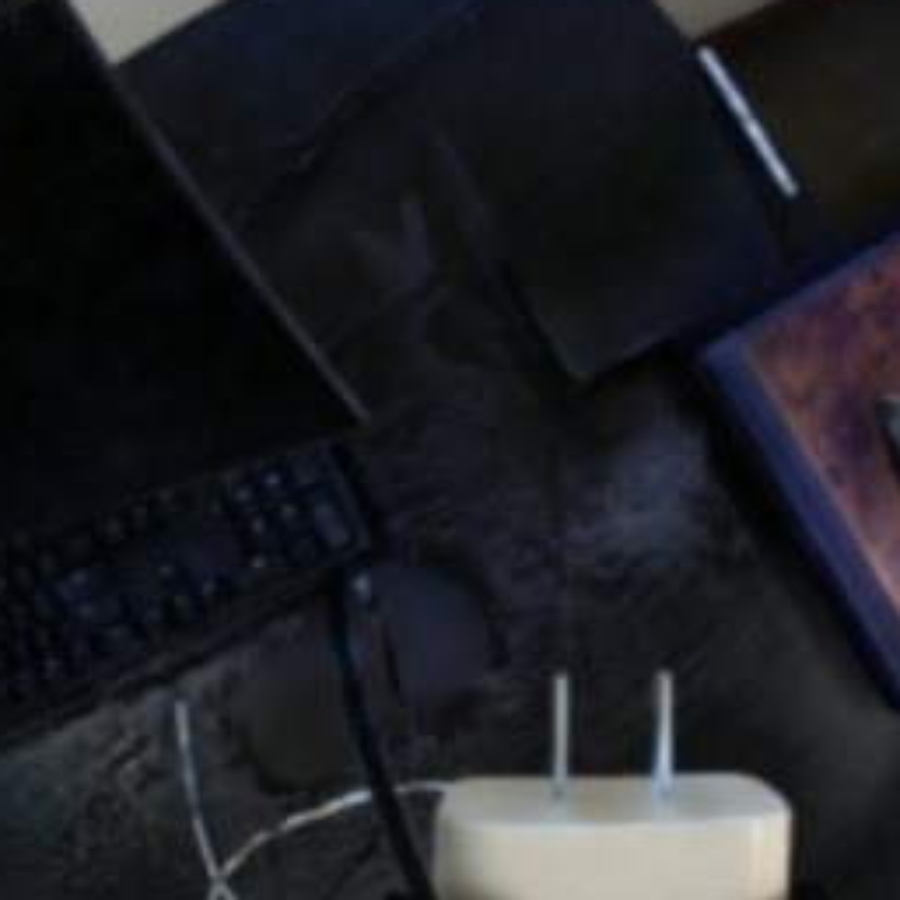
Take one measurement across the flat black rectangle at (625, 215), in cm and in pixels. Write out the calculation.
Real span ≈ 12.5 cm
Edge pixels: (592, 154), (686, 325)
Span in the image = √((686 - 592)² + (325 - 154)²) = 195 px
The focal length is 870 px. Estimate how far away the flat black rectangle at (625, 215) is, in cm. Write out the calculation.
Depth = focal length · real span / span in the image = 870 · 12.5 / 195 = 55.8 cm
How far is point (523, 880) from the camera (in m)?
0.08
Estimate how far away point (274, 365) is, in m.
0.31
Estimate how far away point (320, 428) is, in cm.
39.5
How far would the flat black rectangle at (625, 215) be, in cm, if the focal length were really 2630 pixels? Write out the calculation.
Depth = focal length · real span / span in the image = 2630 · 12.5 / 195 = 168.6 cm
